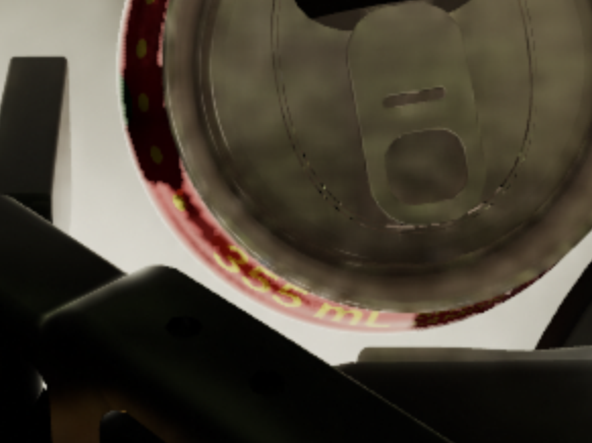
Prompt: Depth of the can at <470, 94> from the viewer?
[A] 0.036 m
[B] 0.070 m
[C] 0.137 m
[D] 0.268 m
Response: [C] 0.137 m

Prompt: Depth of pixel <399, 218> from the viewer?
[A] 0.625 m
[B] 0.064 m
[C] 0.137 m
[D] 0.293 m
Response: [C] 0.137 m

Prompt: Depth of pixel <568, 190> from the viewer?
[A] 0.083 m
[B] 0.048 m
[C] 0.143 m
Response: [C] 0.143 m

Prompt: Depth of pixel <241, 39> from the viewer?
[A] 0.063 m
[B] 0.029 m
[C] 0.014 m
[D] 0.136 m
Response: [D] 0.136 m

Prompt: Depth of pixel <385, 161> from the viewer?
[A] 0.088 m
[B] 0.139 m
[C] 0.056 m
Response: [B] 0.139 m

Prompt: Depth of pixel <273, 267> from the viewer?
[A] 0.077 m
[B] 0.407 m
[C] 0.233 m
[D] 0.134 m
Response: [D] 0.134 m

